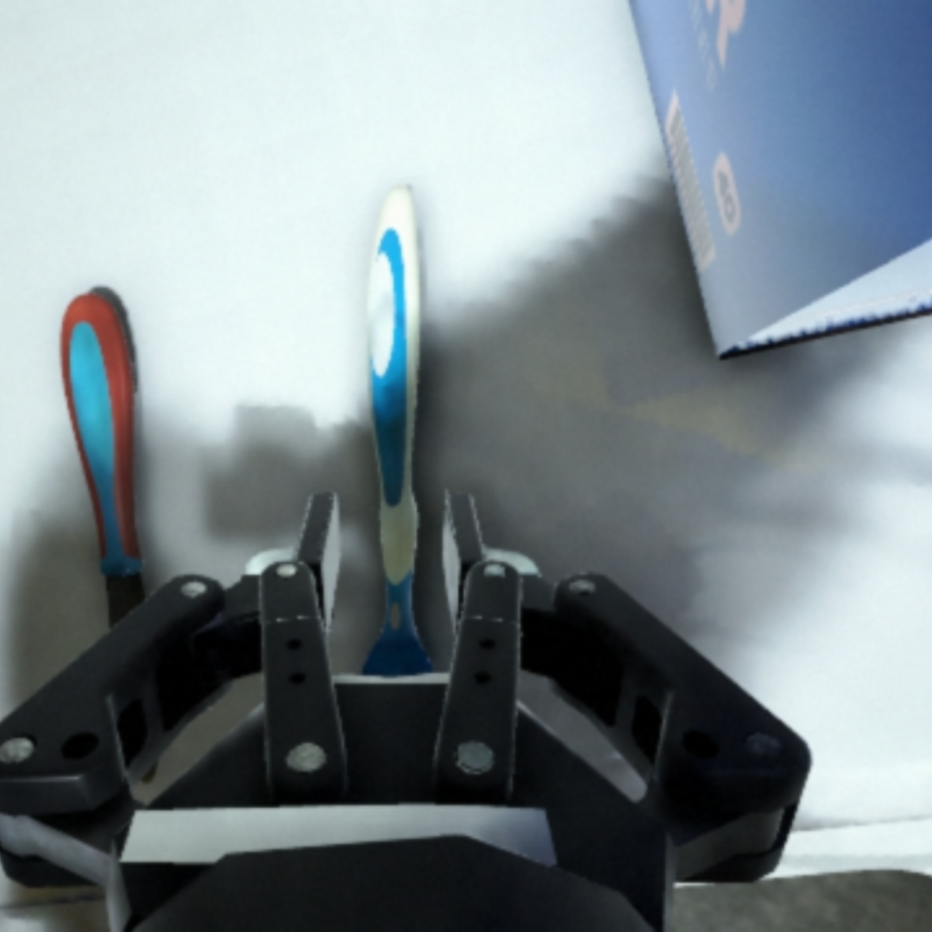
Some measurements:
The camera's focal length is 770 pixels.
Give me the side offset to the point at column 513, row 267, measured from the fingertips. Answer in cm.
Right 3.6 centimeters

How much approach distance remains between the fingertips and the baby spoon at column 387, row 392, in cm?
2.1 centimeters

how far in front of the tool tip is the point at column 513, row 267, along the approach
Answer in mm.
42 millimeters

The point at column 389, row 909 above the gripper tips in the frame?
No

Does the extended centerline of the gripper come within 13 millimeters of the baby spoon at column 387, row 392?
No

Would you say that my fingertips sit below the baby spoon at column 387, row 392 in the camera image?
Yes

